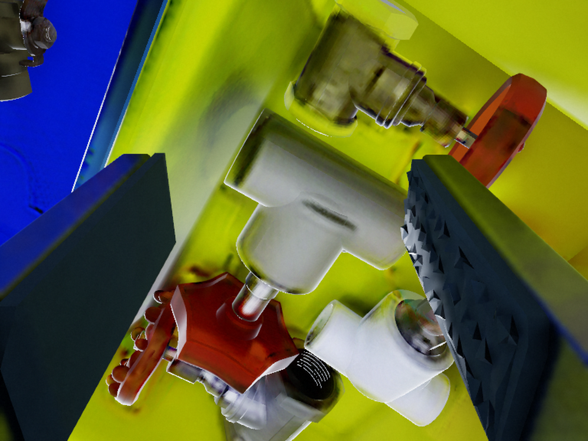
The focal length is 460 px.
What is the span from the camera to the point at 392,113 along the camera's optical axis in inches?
5.79

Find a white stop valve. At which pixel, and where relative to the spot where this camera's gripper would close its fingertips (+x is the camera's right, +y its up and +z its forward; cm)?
(412, 367), offset (4.9, -6.2, 8.8)

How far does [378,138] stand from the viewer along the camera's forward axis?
0.183 m

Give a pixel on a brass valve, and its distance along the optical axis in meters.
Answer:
(362, 66), 0.145 meters

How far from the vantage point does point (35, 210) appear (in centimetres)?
24.3

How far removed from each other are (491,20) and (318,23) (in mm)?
63

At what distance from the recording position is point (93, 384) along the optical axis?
6.1 centimetres

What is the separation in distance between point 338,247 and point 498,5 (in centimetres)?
9.4

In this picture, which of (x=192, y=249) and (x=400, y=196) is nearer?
(x=400, y=196)

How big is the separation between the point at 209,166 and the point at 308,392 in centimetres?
13.0

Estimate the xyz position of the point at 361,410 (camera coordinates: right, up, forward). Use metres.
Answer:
(0.038, -0.108, 0.262)

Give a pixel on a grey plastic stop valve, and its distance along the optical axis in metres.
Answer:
(295, 251), 0.169 metres

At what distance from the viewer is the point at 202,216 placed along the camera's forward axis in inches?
8.52

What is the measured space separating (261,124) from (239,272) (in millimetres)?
95

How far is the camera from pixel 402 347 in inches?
7.20

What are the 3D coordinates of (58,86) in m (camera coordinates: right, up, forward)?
(-0.104, 0.059, 0.204)

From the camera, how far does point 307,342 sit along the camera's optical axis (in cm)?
21.3

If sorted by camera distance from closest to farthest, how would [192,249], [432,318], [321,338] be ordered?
[432,318]
[321,338]
[192,249]

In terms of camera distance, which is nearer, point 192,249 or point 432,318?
point 432,318

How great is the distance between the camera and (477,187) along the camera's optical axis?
7.4cm
